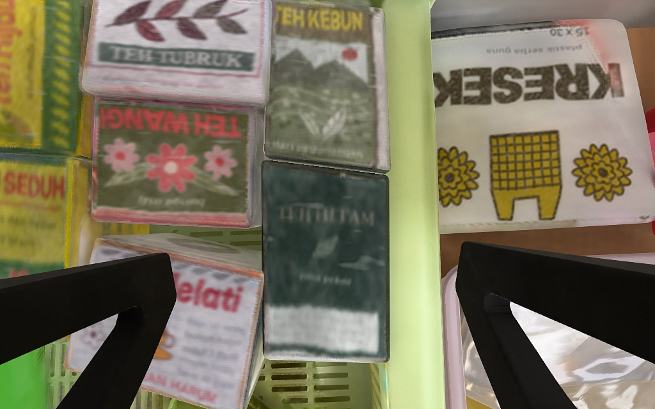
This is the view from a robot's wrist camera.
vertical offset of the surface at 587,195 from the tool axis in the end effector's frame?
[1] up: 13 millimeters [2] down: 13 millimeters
[2]
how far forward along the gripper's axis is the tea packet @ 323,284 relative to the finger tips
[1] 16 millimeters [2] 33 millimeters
[2]
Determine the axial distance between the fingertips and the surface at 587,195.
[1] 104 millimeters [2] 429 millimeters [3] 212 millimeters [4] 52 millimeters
[1]
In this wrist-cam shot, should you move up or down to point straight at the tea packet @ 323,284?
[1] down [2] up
[1]
